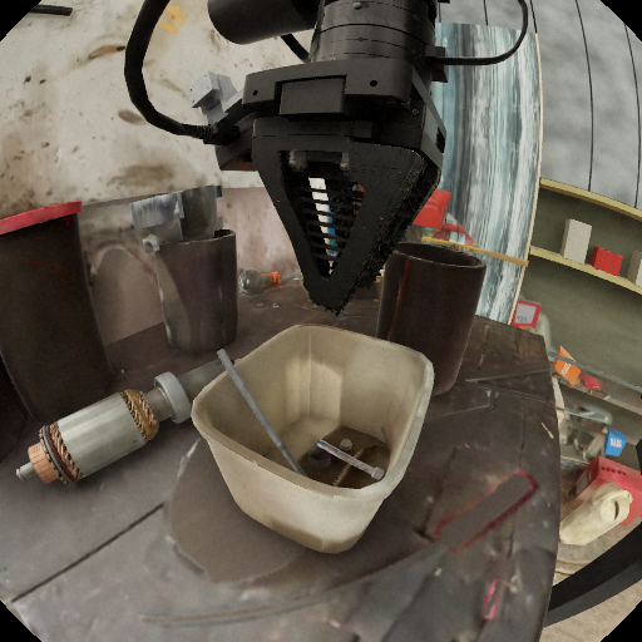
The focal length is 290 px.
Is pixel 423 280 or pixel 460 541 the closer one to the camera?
pixel 460 541

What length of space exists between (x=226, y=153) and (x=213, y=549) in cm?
22.9

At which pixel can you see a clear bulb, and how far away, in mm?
(257, 281), 461 mm

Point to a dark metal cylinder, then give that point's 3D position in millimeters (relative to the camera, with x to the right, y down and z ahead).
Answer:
(196, 291), at (-127, -30, 279)

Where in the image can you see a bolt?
(374, 470)

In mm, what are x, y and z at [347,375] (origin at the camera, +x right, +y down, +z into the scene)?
(19, 39, 205)

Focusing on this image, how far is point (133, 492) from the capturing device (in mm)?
146

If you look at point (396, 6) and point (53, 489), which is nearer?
point (396, 6)

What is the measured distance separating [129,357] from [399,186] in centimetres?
33.0

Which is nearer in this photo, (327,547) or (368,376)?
(327,547)

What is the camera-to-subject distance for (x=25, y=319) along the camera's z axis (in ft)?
0.47

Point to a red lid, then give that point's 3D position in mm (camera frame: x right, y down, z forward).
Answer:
(68, 206), at (-189, -86, 150)

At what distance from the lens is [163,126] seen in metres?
0.10

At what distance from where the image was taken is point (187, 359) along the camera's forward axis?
297 mm

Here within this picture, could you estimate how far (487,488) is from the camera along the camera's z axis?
0.16 meters

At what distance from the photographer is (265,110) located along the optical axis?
0.456 feet

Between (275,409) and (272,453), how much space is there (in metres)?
0.03

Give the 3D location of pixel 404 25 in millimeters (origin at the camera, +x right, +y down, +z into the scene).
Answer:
(33, -116, 70)

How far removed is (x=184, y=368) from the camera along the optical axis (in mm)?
282

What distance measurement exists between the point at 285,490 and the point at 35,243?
232mm

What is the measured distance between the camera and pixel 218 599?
0.313 ft
